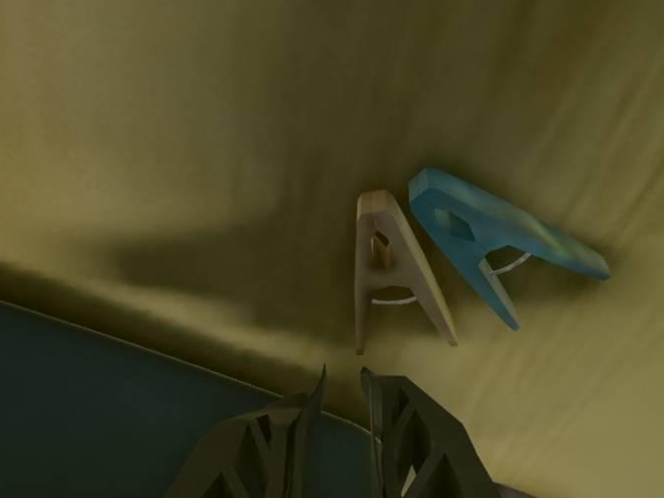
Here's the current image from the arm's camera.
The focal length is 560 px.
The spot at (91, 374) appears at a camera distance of 167 millimeters.
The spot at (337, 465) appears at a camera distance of 185 millimeters.
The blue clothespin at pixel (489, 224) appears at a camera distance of 129 millimeters.
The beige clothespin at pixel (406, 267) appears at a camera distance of 140 millimeters.
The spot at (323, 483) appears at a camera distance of 177 millimeters.
